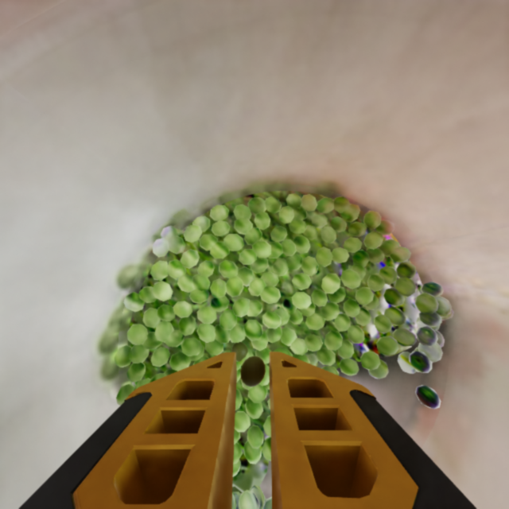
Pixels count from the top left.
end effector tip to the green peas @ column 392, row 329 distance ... 0.098 meters
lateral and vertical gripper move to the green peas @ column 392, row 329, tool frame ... right by 0.085 meters, down by 0.021 meters
